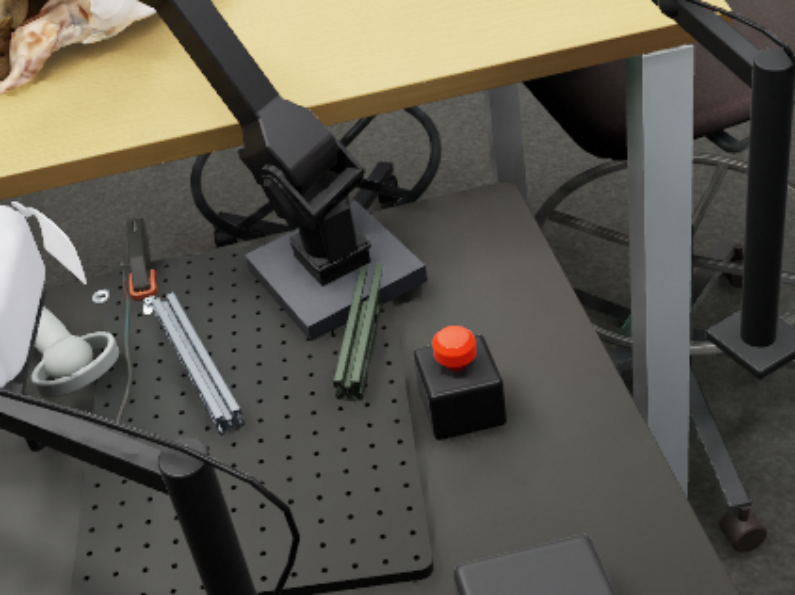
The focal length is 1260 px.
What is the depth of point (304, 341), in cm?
126.0
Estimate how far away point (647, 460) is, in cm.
108.7
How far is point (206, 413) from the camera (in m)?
1.20
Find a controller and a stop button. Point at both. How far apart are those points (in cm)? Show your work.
Controller: at (70, 349), depth ~ 127.9 cm
Stop button: at (454, 409), depth ~ 112.0 cm
Gap in the image plane ~ 37.2 cm
Depth gap = 127.9 - 112.0 = 15.9 cm
Straight-line distance = sqrt(gap in the image plane**2 + depth gap**2) = sqrt(37.2**2 + 15.9**2) = 40.5 cm
